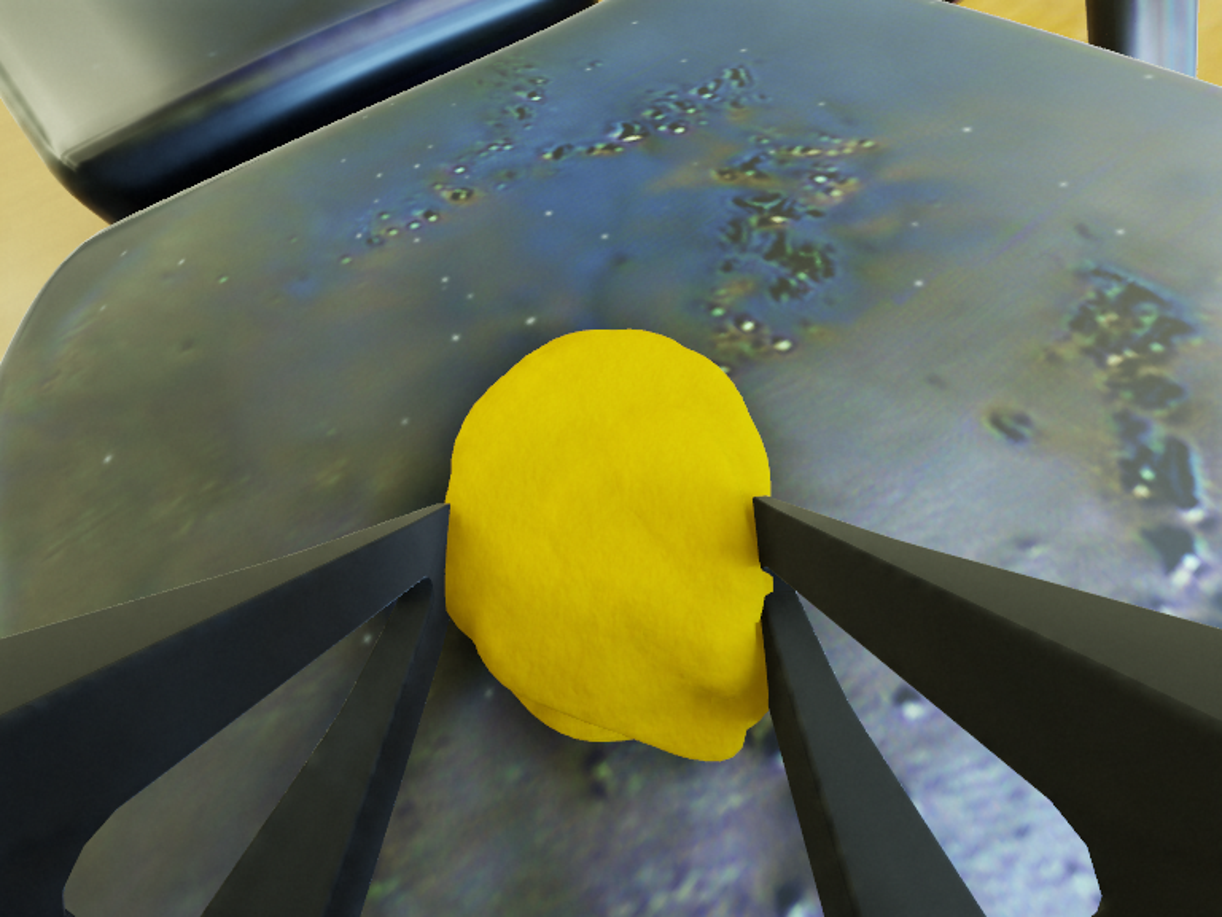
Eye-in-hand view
**Question:** How far should the jaws open to grab the yellow cloth at column 621, row 538? (Unit: millimetres) Just the number.
**Answer:** 53

**Question:** Guess how far the yellow cloth at column 621, row 538 is from the lens. (Unit: millimetres) Just the number.
**Answer:** 71

